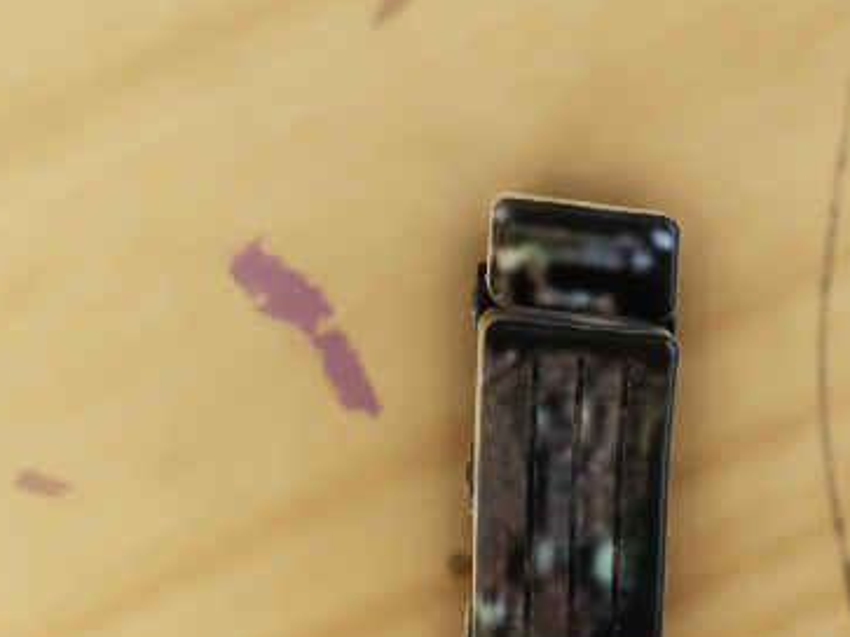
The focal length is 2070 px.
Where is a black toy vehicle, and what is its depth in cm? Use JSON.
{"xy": [542, 619], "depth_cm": 24.3}
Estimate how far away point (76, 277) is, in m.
0.258
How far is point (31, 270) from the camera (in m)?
0.258
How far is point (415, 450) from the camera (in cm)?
26.2
